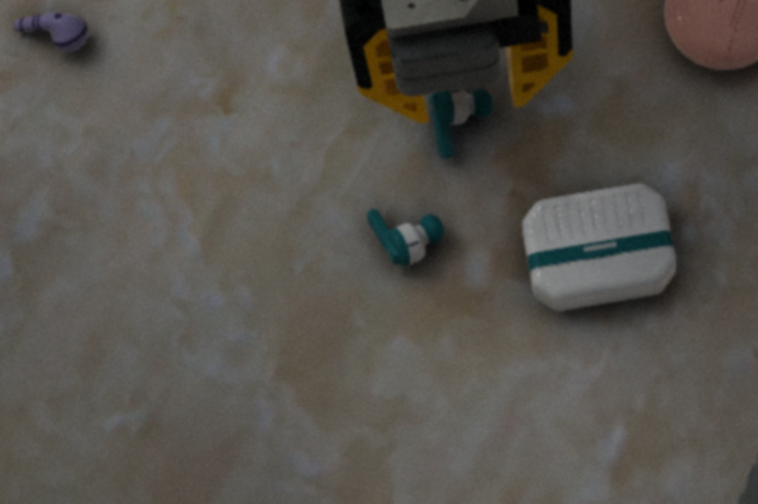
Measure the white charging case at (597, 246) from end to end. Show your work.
Real size ≈ 6.1 cm
Edges: (527, 259), (671, 234)
Size in the image = √((671 − 527)² + (259 − 234)²) = 146 px
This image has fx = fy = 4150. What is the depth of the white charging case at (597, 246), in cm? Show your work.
Distance = focal length × real size ÷ size in the image = 4150 × 6.1 ÷ 146 = 173.4 cm
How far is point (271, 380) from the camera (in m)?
1.724
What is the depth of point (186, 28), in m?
1.776
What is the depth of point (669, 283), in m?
1.736
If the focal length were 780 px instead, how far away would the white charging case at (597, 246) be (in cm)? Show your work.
Distance = focal length × real size ÷ size in the image = 780 × 6.1 ÷ 146 = 32.6 cm
